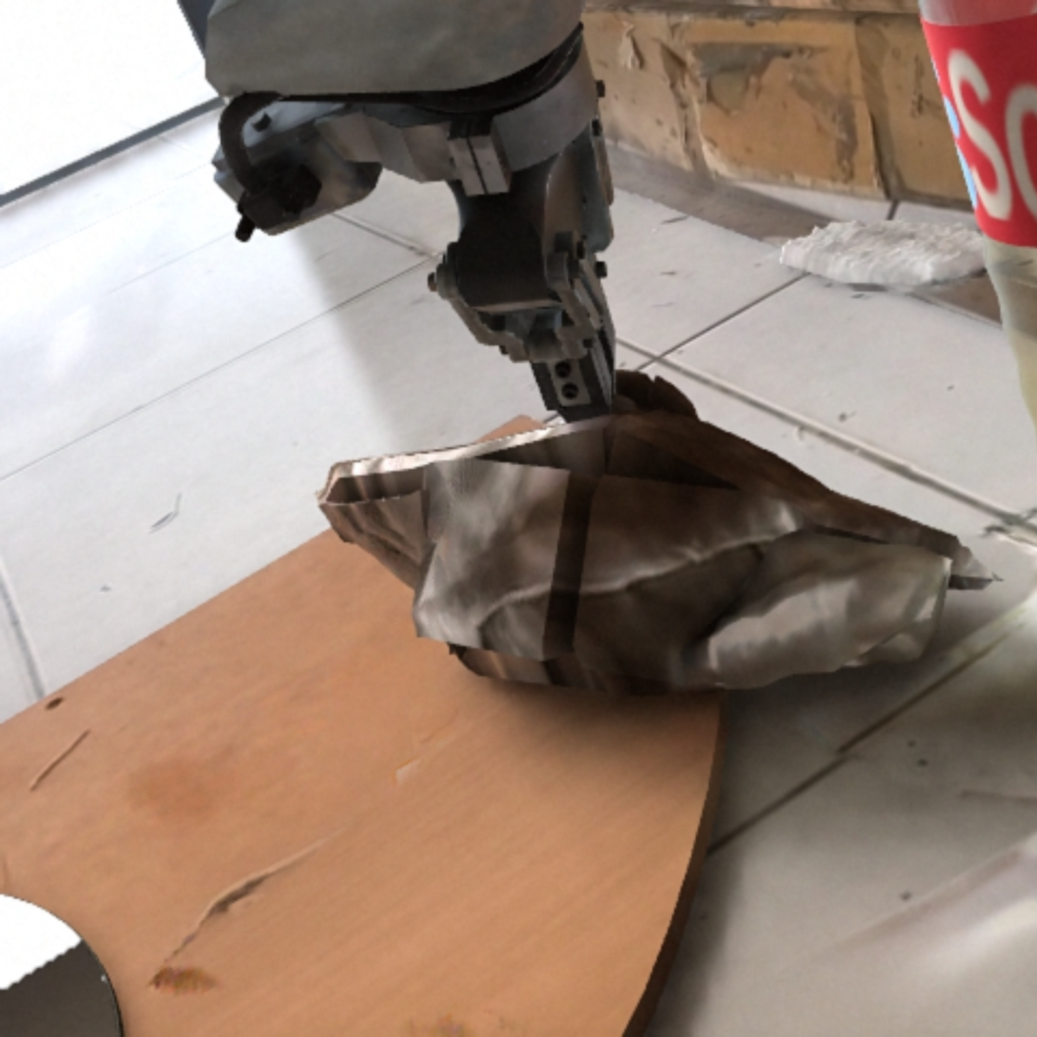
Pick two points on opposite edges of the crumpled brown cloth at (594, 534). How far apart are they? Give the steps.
Actual size ≈ 18.0 cm
Edge pixels: (358, 545), (911, 520)
Size in pixels = √((911 − 358)² + (545 − 520)²) = 554 px
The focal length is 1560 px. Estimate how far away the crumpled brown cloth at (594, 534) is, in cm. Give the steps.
Distance from the camera = focal length × actual size ÷ size in pixels = 1560 × 18.0 ÷ 554 = 50.7 cm
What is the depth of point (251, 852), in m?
0.490
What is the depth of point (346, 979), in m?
0.424
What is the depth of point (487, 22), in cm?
36.5
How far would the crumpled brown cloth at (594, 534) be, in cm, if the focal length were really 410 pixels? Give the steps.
Distance from the camera = focal length × actual size ÷ size in pixels = 410 × 18.0 ÷ 554 = 13.3 cm
